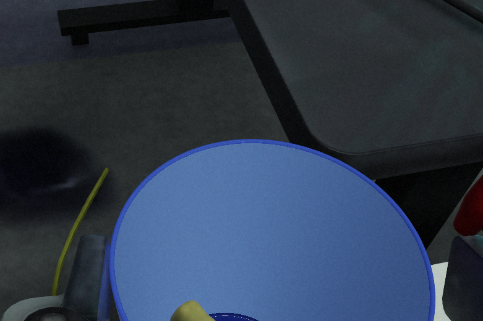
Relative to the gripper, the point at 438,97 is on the right.
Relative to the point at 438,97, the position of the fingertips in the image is lower.
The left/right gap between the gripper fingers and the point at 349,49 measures 5.9 centimeters to the right.
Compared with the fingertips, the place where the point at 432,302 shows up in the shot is lower.
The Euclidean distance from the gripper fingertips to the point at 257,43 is 15.4 centimeters.
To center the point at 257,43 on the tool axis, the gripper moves 1.8 centimeters to the right and 3.5 centimeters up.
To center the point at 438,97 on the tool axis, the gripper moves 9.2 centimeters to the right and 1.6 centimeters up.
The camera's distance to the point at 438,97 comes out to 27.6 centimeters.
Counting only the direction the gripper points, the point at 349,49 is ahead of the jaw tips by 13.8 centimeters.
